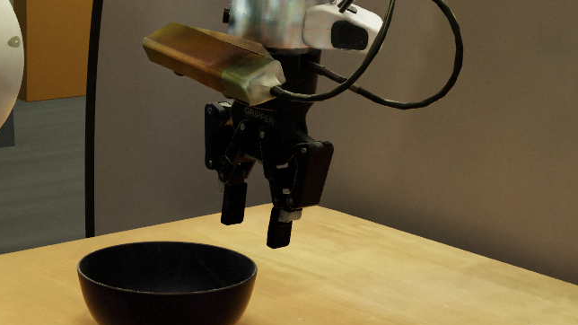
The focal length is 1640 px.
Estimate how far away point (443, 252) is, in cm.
187.0
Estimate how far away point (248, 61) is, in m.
1.296
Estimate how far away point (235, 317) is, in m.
1.528
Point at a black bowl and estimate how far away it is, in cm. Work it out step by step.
Position in the image: (163, 291)
Edge pixels: (83, 296), (251, 296)
Span in the image = 251 − 83 = 168 px
True span ≈ 15.5 cm
Distance = focal length × true span ÷ span in the image = 1640 × 15.5 ÷ 168 = 151.3 cm
